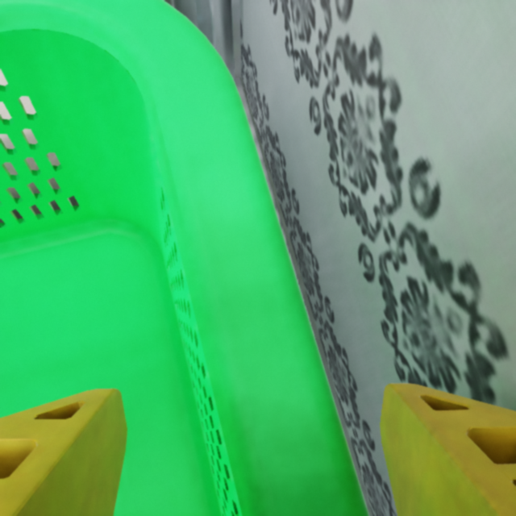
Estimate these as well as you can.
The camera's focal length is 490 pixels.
Which way in the onboard image, up or down, gets the tool pointing at the surface at 460,67?
A. down B. up
B

Which way in the onboard image, up or down, gets the tool pointing at the surface at 350,85?
A. up B. down
A

how far is the surface at 484,349 off the gripper centerline, left or right?
A. 4.8 centimetres left B. 4.8 centimetres right
B

The surface at 484,349: how far in front of the fingers, along the direction the hand points?
0.8 centimetres

